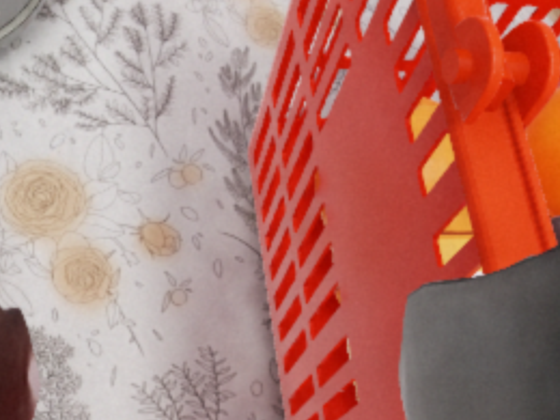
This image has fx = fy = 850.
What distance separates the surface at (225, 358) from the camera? 38.3 centimetres
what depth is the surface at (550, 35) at 16.4 centimetres
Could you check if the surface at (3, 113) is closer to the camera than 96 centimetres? yes
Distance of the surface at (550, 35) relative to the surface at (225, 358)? 25.3 centimetres
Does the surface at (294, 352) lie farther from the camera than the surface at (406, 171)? yes
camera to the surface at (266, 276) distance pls 39.2 centimetres
